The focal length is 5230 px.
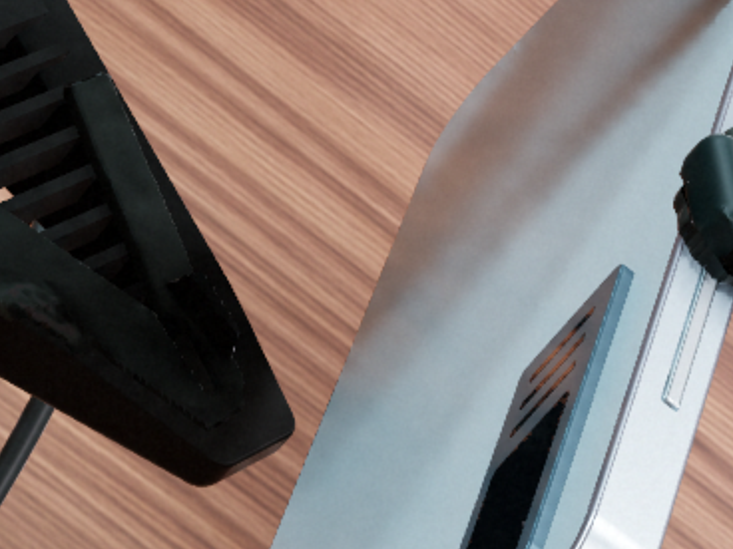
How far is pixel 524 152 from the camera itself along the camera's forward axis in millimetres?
511

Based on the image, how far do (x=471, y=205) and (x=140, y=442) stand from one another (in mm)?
42

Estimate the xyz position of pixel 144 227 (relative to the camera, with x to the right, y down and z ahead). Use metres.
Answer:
(-0.023, -0.005, 0.544)

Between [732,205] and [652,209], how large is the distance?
0.018 metres

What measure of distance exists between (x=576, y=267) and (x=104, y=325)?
0.268ft

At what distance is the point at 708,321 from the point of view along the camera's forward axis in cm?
43.3

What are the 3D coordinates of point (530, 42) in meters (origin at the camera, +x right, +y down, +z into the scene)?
(0.017, -0.024, 0.543)

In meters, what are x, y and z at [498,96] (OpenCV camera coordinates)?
(0.014, -0.018, 0.539)

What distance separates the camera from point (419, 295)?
1.676 ft

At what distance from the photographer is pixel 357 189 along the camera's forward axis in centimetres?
81.4

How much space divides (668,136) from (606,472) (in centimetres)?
6.0

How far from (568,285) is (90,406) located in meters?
0.082

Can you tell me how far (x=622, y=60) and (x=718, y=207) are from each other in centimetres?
6.7

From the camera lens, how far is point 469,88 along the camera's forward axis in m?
0.851

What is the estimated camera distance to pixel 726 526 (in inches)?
32.02

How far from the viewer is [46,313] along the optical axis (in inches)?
20.76

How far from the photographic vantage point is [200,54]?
0.812 meters

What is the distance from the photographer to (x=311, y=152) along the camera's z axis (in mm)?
813
